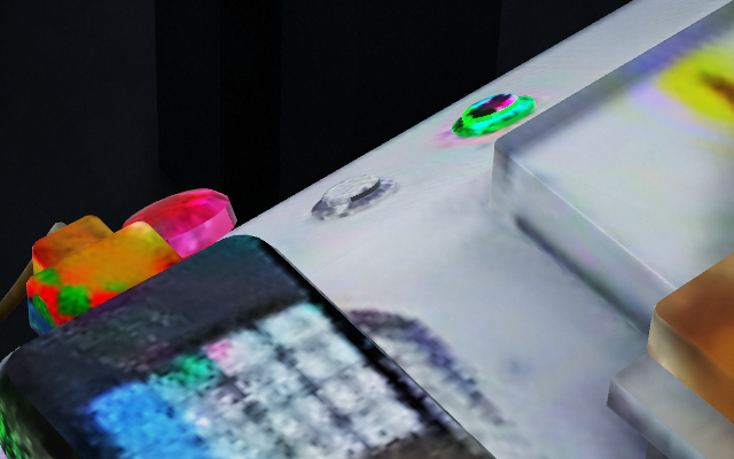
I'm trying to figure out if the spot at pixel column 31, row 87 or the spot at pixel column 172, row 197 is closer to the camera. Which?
The spot at pixel column 172, row 197.

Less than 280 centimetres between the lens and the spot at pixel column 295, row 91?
Yes.

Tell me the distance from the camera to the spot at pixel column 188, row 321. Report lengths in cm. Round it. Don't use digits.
Sixty-five centimetres.

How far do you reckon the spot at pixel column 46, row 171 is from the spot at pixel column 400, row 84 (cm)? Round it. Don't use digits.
Twenty-four centimetres.

